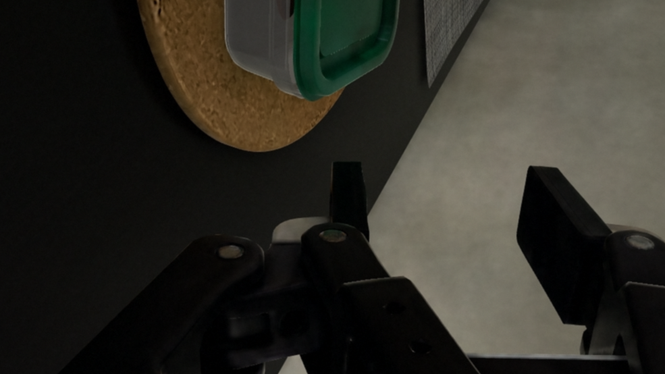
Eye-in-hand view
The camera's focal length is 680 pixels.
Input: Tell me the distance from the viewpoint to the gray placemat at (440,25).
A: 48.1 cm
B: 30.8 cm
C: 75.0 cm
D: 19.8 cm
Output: A: 48.1 cm
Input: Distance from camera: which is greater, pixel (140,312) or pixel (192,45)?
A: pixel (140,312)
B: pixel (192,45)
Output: B: pixel (192,45)
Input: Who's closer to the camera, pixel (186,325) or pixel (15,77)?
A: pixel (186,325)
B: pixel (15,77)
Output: A: pixel (186,325)
